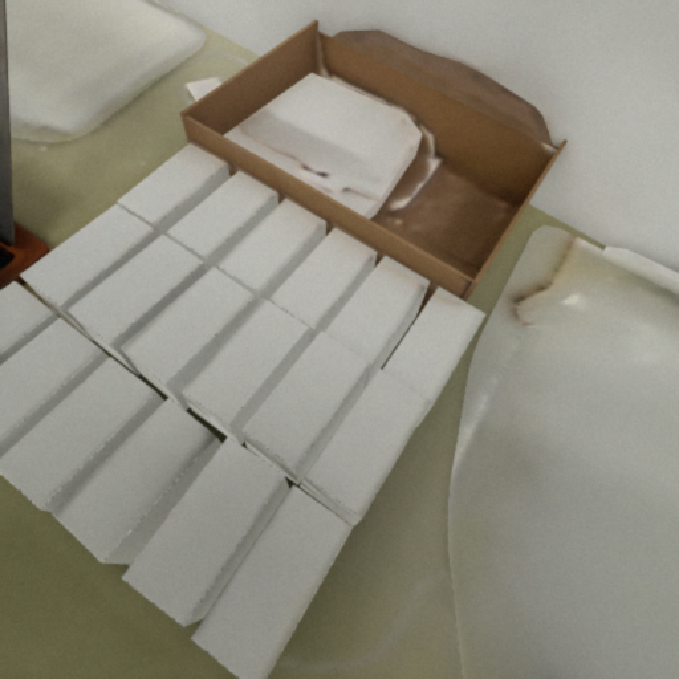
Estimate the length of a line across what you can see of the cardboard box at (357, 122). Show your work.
Real size ≈ 25.4 cm
Edges: (265, 54), (508, 234)
Size in pixels = √((508 - 265)² + (234 - 54)²) = 302 px
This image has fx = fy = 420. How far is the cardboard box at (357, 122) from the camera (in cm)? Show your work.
Distance = focal length · real size / size in pixels = 420 · 25.4 / 302 = 35.3 cm
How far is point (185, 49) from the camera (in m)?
0.437
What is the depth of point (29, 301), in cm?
25.1
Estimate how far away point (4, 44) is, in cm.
22.8
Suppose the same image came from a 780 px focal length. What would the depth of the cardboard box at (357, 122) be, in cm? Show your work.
Distance = focal length · real size / size in pixels = 780 · 25.4 / 302 = 65.6 cm
